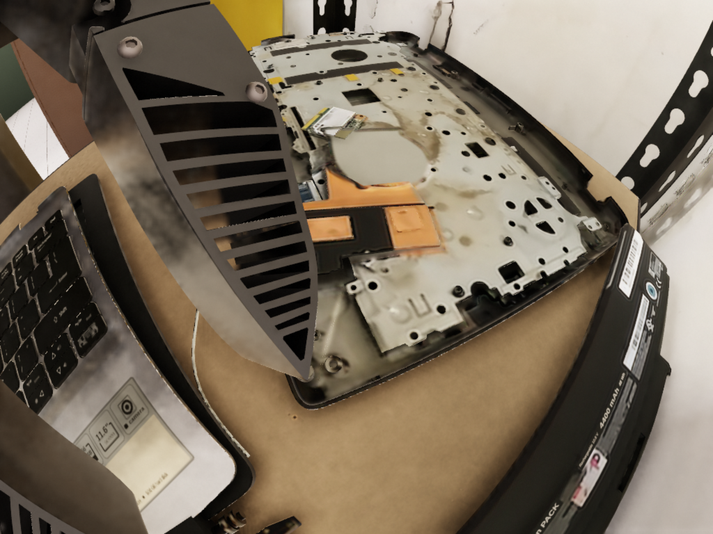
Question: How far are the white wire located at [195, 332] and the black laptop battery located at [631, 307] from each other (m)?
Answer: ~0.179 metres.

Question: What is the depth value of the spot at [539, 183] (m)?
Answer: ~0.146 metres.

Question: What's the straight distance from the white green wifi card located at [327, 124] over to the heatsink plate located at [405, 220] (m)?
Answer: ~0.078 metres.

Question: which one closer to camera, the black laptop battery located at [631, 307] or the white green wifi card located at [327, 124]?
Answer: The black laptop battery.

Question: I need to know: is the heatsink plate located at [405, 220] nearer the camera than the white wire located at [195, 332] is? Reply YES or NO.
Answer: NO.

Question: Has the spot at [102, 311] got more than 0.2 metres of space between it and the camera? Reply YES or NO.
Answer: NO.

